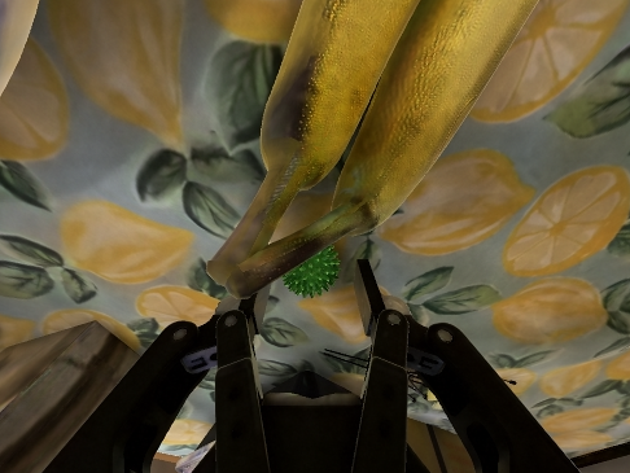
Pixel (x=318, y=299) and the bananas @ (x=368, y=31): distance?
0.146 m.
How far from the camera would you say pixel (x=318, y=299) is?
0.160 m.
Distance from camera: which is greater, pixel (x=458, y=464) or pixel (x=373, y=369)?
Pixel (x=458, y=464).
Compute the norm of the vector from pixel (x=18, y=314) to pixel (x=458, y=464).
0.479 m.
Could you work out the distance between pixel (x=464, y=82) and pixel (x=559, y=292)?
0.196 m.
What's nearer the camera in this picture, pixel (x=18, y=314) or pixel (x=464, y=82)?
Pixel (x=464, y=82).
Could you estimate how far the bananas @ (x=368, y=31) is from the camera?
0.068 m.
